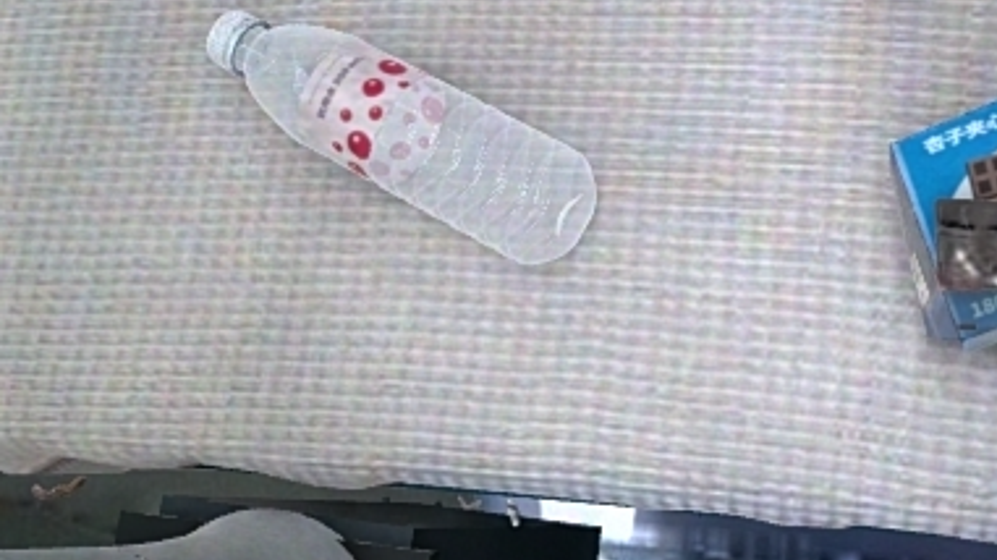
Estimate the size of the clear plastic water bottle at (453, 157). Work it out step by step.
True span ≈ 20.2 cm
Edge pixels: (238, 46), (585, 226)
Apparent span = √((585 - 238)² + (226 - 46)²) = 391 px
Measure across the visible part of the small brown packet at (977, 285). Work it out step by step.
True span ≈ 6.1 cm
Edge pixels: (977, 198), (977, 339)
Apparent span = 339 - 198 = 141 px
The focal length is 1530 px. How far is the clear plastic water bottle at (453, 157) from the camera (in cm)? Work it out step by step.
Depth = focal length · true span / apparent span = 1530 · 20.2 / 391 = 79.0 cm
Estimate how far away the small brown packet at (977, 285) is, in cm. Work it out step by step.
Depth = focal length · true span / apparent span = 1530 · 6.1 / 141 = 66.2 cm
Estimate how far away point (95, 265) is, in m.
0.822
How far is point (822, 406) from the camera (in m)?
0.713
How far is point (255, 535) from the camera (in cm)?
71.7
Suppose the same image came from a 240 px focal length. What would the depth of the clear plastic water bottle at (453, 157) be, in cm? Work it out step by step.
Depth = focal length · true span / apparent span = 240 · 20.2 / 391 = 12.4 cm
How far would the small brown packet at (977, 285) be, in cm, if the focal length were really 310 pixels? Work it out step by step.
Depth = focal length · true span / apparent span = 310 · 6.1 / 141 = 13.4 cm
